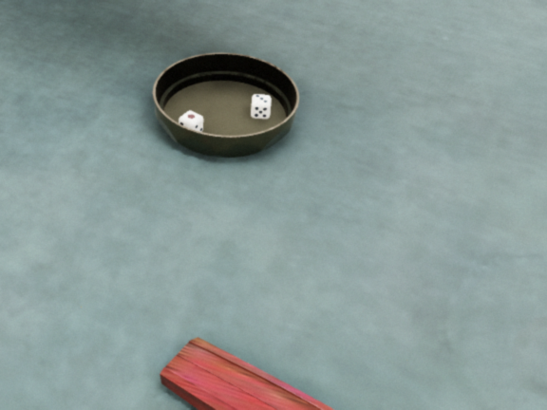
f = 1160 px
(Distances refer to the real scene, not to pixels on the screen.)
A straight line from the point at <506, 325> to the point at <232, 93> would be 8.7 inches long.
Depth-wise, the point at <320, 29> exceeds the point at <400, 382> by 8.8 inches.
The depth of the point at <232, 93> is 26.8 inches.
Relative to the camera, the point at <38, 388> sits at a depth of 20.0 inches.
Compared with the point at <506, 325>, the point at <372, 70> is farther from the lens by 6.3 inches.
